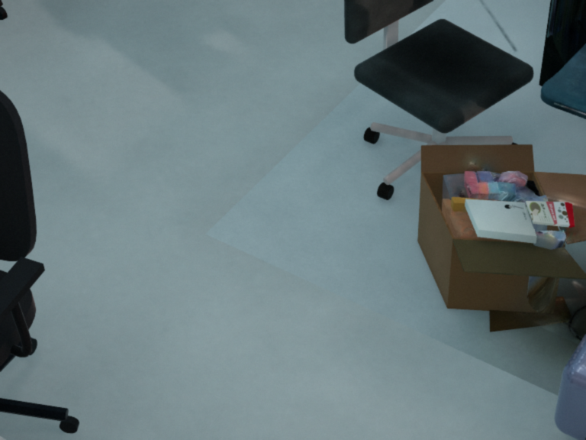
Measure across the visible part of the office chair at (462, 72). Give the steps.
Real span ≈ 62.6 cm
Edge pixels: (354, 72), (533, 72)
Span in pixels = 533 − 354 = 179 px
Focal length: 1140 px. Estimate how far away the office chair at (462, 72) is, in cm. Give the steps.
Depth = focal length × real span / span in pixels = 1140 × 62.6 / 179 = 398.7 cm
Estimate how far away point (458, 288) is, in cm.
371.8
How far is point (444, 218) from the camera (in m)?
3.640
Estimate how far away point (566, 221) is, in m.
3.524
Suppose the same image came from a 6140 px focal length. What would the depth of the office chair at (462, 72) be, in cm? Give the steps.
Depth = focal length × real span / span in pixels = 6140 × 62.6 / 179 = 2147.3 cm
